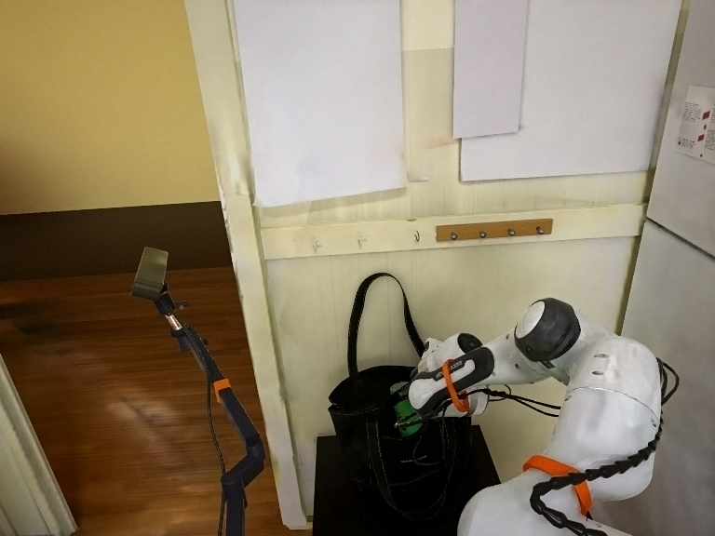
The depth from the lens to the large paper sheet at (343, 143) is 1.21 metres.
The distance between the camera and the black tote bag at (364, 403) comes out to 1.49 metres.
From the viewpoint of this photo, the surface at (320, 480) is 1.48 metres away.
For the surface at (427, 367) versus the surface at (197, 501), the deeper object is the surface at (197, 501).
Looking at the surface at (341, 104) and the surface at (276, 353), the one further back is the surface at (276, 353).
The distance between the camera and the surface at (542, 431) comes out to 1.71 metres.
